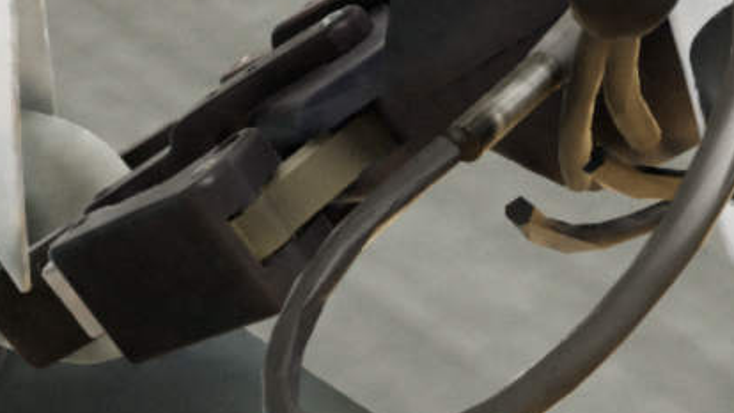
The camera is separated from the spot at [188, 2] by 7.4 feet.
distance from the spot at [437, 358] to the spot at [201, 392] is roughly 4.1 feet
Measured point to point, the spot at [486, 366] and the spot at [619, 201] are 0.7 feet apart.
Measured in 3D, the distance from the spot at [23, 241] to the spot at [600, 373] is 4.4 feet.
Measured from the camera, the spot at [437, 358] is 6.3 feet away.
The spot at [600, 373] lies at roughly 6.4 feet from the camera.
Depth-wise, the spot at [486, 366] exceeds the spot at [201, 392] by 4.1 feet.
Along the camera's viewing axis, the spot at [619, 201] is 6.8 feet out.
